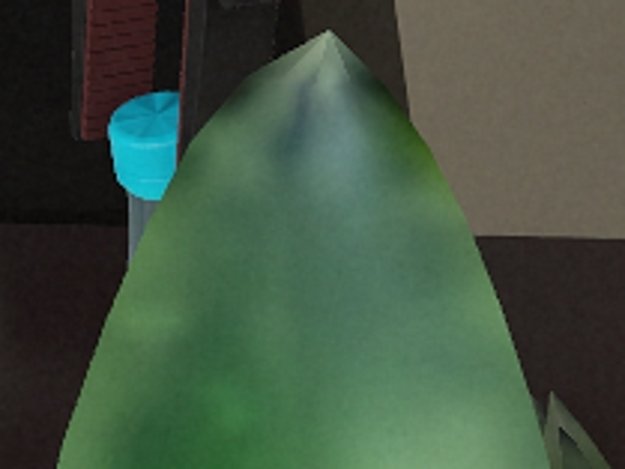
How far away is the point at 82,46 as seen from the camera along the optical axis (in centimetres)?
91.7

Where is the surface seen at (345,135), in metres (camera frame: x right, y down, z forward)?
(0.004, -0.011, 0.358)

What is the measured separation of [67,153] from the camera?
1.317 m

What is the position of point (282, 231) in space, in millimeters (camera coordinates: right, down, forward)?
(-3, 0, 356)

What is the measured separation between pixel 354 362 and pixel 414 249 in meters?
0.014

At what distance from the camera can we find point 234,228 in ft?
1.165

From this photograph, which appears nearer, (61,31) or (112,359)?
(112,359)

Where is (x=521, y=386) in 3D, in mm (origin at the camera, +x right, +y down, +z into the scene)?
(22, 16, 343)

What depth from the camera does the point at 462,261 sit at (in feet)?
1.142

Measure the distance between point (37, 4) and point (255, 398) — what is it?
93.8 cm

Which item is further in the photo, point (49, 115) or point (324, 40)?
point (49, 115)

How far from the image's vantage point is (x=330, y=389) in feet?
1.155

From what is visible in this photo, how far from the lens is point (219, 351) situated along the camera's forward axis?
352 mm

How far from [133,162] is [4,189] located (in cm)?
44.1

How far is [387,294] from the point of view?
351 mm

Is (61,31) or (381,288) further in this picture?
(61,31)

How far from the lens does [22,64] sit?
51.04 inches

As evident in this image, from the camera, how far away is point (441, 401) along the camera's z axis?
347mm
